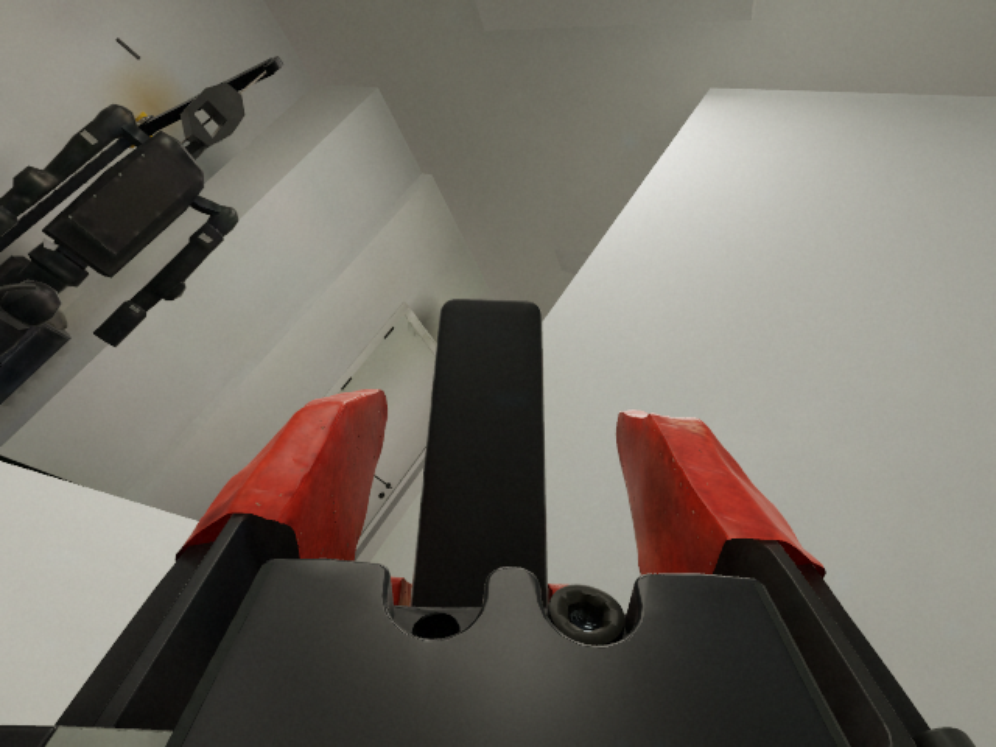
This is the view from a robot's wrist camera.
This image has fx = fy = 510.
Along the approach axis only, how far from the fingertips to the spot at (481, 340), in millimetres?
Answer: 16 millimetres.
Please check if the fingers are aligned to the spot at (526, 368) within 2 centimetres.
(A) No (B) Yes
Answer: B
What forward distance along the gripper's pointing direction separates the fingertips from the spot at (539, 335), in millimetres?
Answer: 18 millimetres.
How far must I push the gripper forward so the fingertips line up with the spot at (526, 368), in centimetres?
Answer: 0.9 centimetres.
